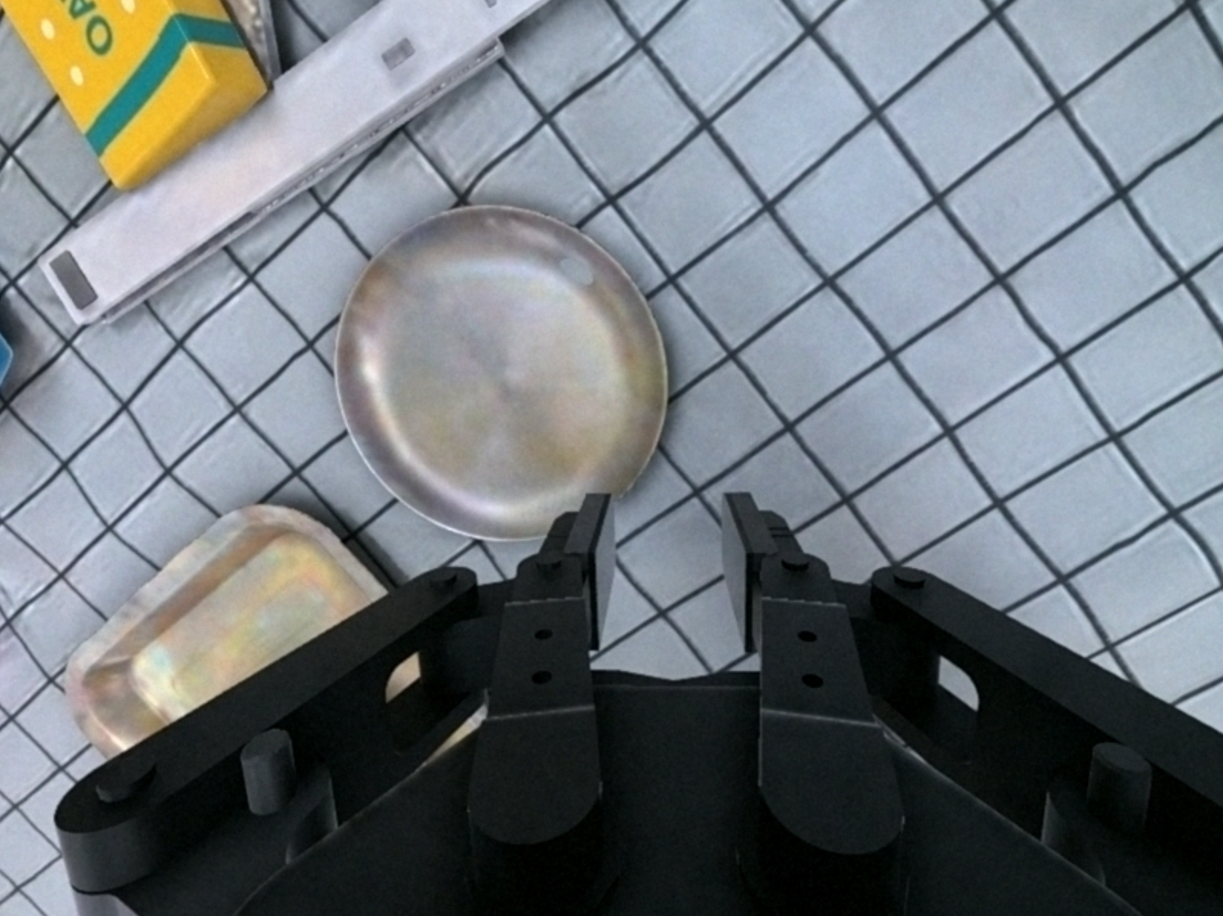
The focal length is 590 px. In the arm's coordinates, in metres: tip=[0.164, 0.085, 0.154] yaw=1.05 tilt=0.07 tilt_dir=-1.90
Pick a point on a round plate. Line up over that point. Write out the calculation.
Round plate: at (521, 417)
Spot straight below the gripper: (681, 431)
Error right in the picture ≈ -0.067 m
Error up in the picture ≈ 0.006 m
Picture right, in the arm's axes = (cos(yaw), sin(yaw)) = (cos(1.05), sin(1.05)) = (0.498, 0.867)
Picture up, in the arm's axes = (-sin(yaw), cos(yaw)) = (-0.867, 0.498)
Move = error right × picture right + error up × picture up = -0.067 × (0.498, 0.867) + 0.006 × (-0.867, 0.498) = (-0.039, -0.055) m
Target = tip + move = (0.164, 0.085) + (-0.039, -0.055) = (0.125, 0.030) m
Length of the move = √((-0.039)² + (-0.055)²) = 0.067 m
Lined up before the move (within 0.02 m)? 0.067 ≥ 0.02, so no
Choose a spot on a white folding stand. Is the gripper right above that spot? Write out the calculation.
White folding stand: at (402, 68)
Spot straight below the gripper: (681, 431)
Error right in the picture ≈ -0.099 m
Error up in the picture ≈ 0.140 m
Picture right, in the arm's axes = (cos(yaw), sin(yaw)) = (cos(1.05), sin(1.05)) = (0.498, 0.867)
Picture up, in the arm's axes = (-sin(yaw), cos(yaw)) = (-0.867, 0.498)
Move = error right × picture right + error up × picture up = -0.099 × (0.498, 0.867) + 0.140 × (-0.867, 0.498) = (-0.171, -0.016) m
Target = tip + move = (0.164, 0.085) + (-0.171, -0.016) = (-0.007, 0.069) m
Length of the move = √((-0.171)² + (-0.016)²) = 0.172 m
Lined up (within 0.02 m)? 0.172 ≥ 0.02, so no
